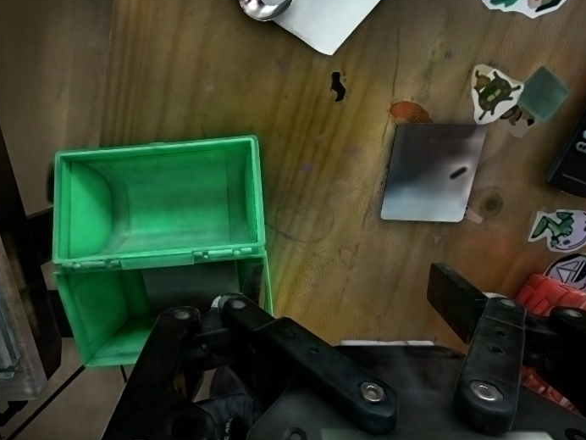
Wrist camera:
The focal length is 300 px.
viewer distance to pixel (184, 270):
24.5 cm
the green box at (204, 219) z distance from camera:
23.7 cm
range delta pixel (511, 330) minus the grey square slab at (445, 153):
-14.7 cm
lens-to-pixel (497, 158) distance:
24.7 cm
